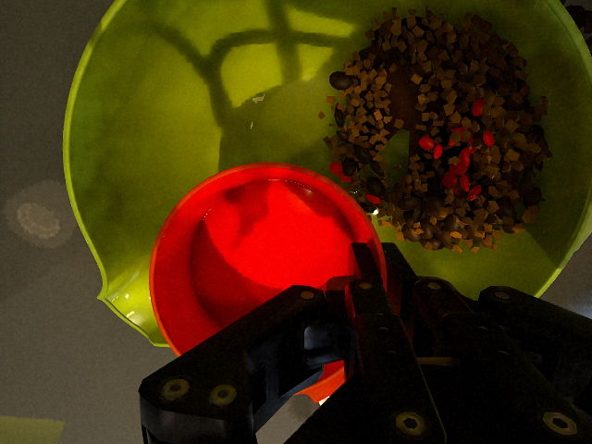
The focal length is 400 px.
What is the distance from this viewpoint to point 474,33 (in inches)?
6.04

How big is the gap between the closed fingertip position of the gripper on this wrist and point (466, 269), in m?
0.061

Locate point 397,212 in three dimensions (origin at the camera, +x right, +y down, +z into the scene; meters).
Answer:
(0.052, -0.005, 0.208)

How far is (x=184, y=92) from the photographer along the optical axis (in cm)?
19.0

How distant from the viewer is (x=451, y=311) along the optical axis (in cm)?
10.9

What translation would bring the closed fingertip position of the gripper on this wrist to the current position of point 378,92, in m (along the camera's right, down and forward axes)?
(0.007, -0.078, 0.019)

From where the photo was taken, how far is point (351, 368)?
10.4 centimetres

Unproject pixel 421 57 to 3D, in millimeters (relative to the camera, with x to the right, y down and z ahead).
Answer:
(52, -69, 169)

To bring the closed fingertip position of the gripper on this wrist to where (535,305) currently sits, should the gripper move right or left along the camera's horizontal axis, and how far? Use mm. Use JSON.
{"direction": "right", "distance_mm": 36}

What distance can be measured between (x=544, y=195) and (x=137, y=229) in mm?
176

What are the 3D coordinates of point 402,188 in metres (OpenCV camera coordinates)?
(0.054, -0.017, 0.202)

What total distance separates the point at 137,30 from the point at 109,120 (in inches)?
1.51

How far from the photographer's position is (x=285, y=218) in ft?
0.626

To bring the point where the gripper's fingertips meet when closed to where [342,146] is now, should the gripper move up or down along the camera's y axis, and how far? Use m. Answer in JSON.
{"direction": "up", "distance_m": 0.059}

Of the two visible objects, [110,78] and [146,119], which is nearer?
[110,78]

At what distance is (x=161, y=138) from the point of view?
0.195 metres

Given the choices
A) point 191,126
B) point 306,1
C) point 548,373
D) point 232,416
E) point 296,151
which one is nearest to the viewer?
point 232,416

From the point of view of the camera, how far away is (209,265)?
192mm

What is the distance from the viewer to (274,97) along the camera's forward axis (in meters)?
0.208

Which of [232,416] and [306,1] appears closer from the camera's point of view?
[232,416]

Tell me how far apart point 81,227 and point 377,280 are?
0.369ft

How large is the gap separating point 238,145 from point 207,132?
0.73 inches

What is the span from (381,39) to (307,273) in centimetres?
11.0

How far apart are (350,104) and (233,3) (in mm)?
75

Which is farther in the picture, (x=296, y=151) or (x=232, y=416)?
(x=296, y=151)

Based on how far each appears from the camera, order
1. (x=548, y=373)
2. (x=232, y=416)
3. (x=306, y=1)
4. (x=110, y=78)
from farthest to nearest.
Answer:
(x=306, y=1), (x=110, y=78), (x=548, y=373), (x=232, y=416)

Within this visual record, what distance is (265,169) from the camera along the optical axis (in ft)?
0.501
